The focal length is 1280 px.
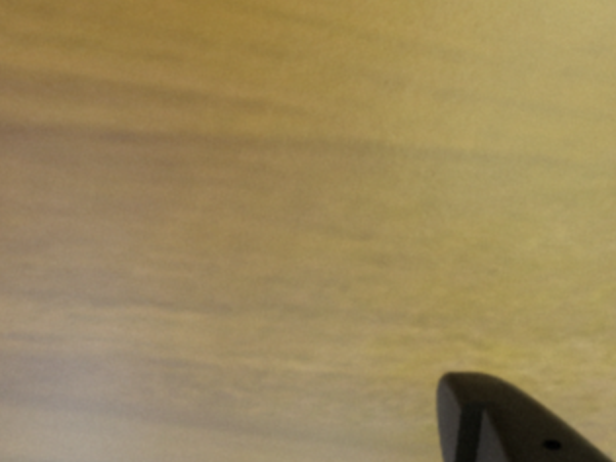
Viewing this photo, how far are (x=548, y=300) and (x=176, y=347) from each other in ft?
0.221

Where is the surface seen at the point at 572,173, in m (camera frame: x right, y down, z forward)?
(0.043, -0.010, 0.216)

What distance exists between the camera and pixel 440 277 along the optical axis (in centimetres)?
22.9

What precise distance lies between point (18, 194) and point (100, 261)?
0.020 metres

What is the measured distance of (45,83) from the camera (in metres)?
0.187

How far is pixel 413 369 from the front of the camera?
24.5cm

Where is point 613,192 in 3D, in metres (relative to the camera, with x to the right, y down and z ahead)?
(0.050, -0.007, 0.220)

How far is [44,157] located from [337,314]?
6.4 centimetres

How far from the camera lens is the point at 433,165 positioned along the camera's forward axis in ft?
0.689

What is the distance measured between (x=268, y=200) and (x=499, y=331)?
0.185ft

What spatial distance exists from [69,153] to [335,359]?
7.0cm

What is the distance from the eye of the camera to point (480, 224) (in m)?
0.221

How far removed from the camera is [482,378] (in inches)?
4.75

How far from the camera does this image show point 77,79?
0.188 metres

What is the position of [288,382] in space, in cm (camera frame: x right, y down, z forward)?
(-0.4, 2.8, 24.3)

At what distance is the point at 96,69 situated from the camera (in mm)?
187

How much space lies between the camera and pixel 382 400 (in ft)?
0.823
